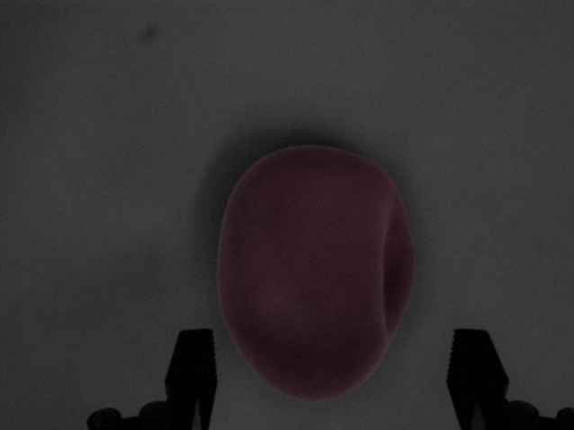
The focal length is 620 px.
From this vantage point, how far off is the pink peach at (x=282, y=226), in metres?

0.161 meters or so.

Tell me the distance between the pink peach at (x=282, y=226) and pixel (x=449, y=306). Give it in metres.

It's about 0.080 meters.

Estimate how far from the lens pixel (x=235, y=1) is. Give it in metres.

About 0.199 meters.

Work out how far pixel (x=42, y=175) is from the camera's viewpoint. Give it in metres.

Close to 0.196 meters.

